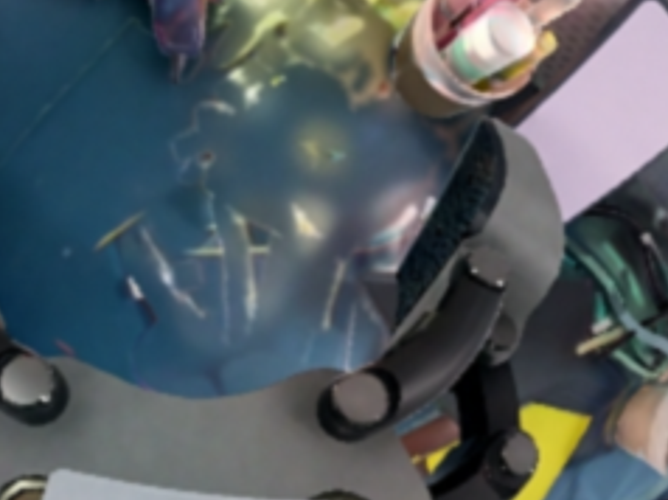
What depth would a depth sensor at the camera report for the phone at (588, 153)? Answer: ~27.4 cm
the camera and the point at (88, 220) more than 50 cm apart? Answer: no
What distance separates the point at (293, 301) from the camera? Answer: ~30.5 cm
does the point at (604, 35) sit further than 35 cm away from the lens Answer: no
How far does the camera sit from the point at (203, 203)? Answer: ~28.9 cm
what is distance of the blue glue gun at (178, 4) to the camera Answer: ~25.3 cm
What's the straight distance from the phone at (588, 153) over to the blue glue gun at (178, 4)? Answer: ~25.3 cm
